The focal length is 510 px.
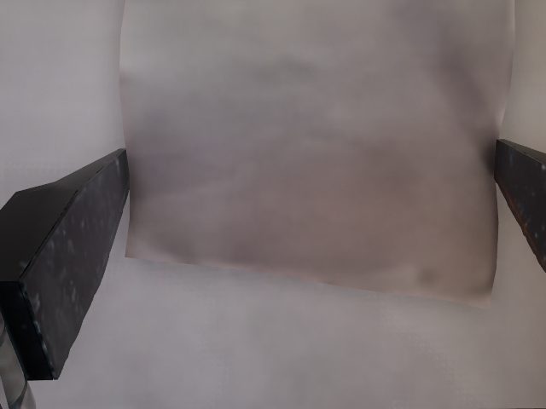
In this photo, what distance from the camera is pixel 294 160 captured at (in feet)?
0.399

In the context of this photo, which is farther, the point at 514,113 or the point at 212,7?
the point at 514,113

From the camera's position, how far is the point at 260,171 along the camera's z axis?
0.399 feet

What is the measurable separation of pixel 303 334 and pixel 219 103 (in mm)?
90

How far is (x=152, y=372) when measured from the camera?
0.581ft

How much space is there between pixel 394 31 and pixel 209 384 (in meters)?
0.129

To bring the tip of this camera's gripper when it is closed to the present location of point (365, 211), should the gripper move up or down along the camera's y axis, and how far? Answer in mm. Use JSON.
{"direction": "down", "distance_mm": 18}

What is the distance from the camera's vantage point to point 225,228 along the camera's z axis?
12.3cm

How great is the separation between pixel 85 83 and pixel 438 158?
107 mm

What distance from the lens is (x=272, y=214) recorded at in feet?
0.405

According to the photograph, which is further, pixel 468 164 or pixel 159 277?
pixel 159 277

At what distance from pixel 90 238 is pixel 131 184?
25 millimetres

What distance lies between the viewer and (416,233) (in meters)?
0.126

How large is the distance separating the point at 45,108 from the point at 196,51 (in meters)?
0.069

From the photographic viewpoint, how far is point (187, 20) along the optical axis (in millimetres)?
114

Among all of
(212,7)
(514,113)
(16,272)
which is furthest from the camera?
(514,113)

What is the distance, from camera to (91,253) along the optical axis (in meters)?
0.098

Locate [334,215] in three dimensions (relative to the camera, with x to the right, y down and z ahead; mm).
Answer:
(15, 3, 124)

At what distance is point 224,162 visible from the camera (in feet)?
0.396

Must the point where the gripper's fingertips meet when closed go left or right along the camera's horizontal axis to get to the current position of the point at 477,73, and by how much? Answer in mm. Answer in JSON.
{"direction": "right", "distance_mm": 38}

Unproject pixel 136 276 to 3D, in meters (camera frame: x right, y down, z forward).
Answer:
(-0.045, 0.024, 0.170)

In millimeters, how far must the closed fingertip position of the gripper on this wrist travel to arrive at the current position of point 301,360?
81

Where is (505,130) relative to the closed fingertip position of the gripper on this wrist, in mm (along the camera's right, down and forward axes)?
(63, -7, 26)

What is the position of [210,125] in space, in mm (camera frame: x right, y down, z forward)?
(-15, -18, 119)

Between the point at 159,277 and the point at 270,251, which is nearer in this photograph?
the point at 270,251

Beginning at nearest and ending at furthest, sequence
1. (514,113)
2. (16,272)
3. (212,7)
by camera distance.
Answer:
(16,272)
(212,7)
(514,113)

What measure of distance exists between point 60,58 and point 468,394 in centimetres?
17.4
